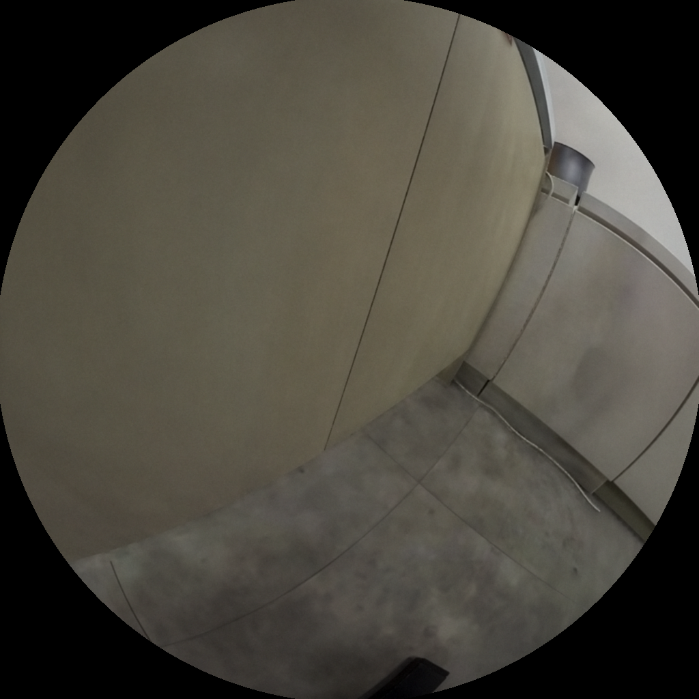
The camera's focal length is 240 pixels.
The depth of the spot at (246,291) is 10.6 cm.
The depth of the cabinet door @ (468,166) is 16.5 cm.
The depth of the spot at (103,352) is 6.5 cm.
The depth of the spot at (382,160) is 10.9 cm.
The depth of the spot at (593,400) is 41.7 cm.
